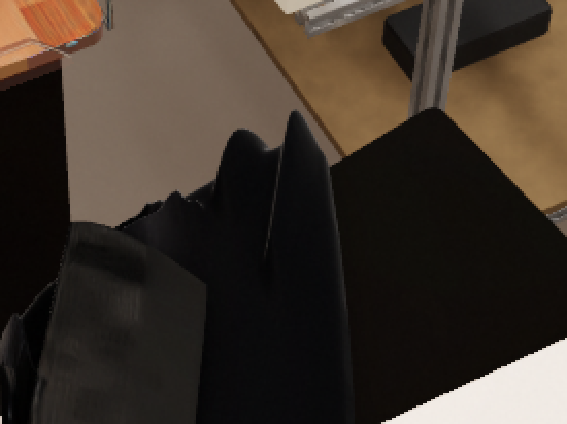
Which lies at a shorter distance from the camera: the point at (423, 87) or the point at (116, 250)?
point at (116, 250)
In this picture, how far from the camera is the point at (429, 385), in meters?
1.29
How far from the camera would you say the point at (363, 352) is, in meters?
1.31
In the actual world, the point at (330, 328) is how far from the point at (429, 385), in meters?
0.07
Range to the point at (423, 334), in meters?
1.32
What distance is the point at (495, 416) from the camera at, in meters?
1.28
For this image, determine the depth of the point at (330, 328). Measure in meters.
1.29
